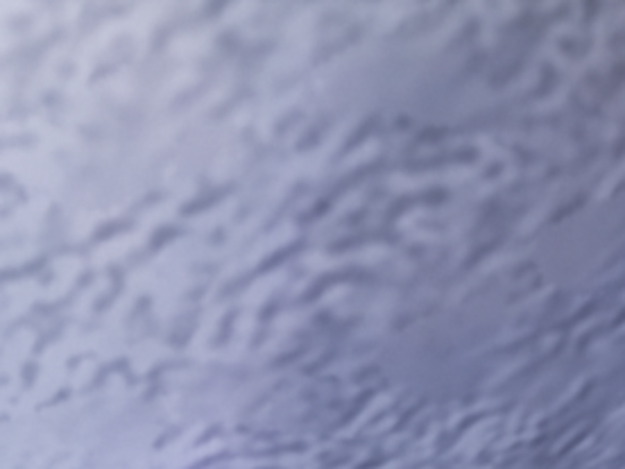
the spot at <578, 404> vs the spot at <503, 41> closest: spot at <503, 41>
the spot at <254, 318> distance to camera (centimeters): 7.7
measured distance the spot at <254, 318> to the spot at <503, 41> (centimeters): 4.3
